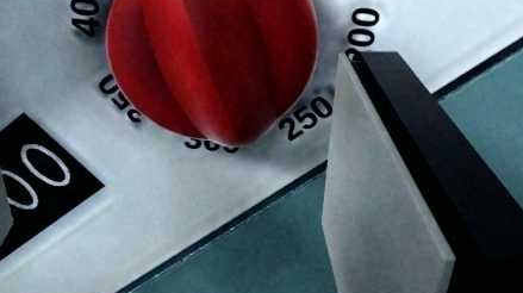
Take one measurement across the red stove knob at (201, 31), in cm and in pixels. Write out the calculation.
Actual size: about 3.7 cm
Edges: (113, 2), (314, 69)
Apparent size = sqrt((314 - 113)^2 + (69 - 2)^2) = 212 px
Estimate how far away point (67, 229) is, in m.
0.119
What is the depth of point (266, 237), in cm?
11.9
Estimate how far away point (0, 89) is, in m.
0.103
